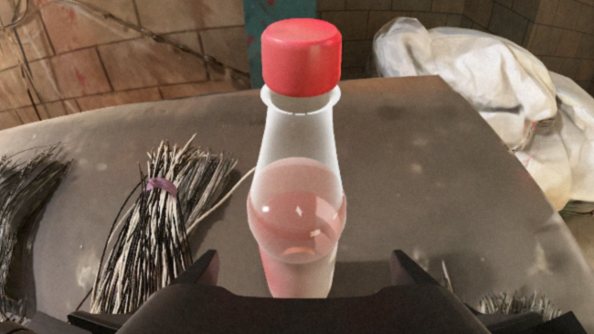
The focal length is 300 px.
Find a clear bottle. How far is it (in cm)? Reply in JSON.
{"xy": [306, 167], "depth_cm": 11.3}
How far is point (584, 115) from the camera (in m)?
0.597
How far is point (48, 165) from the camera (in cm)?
32.2
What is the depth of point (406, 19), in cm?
67.1
